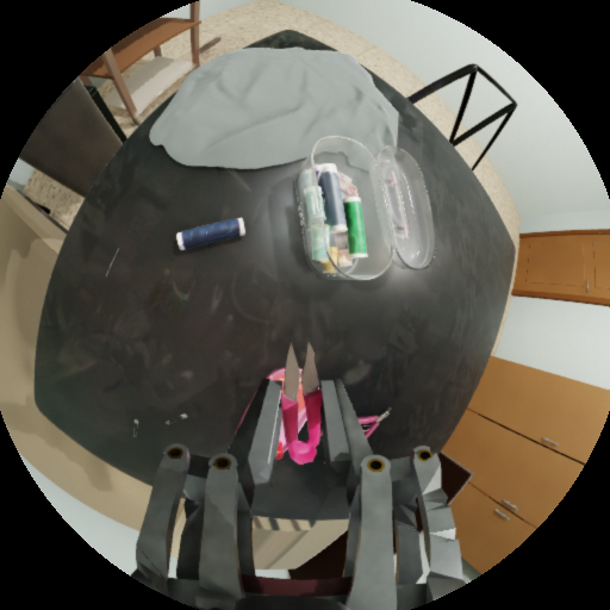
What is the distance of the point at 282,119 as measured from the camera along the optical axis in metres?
0.17

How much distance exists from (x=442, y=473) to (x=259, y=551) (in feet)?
2.10

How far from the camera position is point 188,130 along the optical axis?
15.1cm

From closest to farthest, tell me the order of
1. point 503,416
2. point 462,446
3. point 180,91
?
point 180,91 → point 503,416 → point 462,446

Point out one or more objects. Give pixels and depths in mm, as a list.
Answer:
- grey fabric garment (246, 124): 168 mm
- pink thread snips (291, 405): 120 mm
- clear plastic box (393, 173): 190 mm
- navy thread spool (193, 236): 164 mm
- large blue thread spool (331, 197): 180 mm
- green thread spool (355, 236): 193 mm

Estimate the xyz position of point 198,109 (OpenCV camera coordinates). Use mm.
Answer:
(-110, -202, 146)

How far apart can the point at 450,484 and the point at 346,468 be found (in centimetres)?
67.8

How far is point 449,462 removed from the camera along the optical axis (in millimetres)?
435

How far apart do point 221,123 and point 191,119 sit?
33mm

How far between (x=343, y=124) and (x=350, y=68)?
14.5 centimetres

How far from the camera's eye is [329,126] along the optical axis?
190 millimetres

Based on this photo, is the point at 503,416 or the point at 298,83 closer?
the point at 298,83

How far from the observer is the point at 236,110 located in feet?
0.52

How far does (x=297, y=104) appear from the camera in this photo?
17.9 cm

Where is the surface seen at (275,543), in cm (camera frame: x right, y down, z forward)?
(-9.3, 76.1, 40.8)

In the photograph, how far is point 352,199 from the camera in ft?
0.61

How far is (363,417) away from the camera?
249 mm
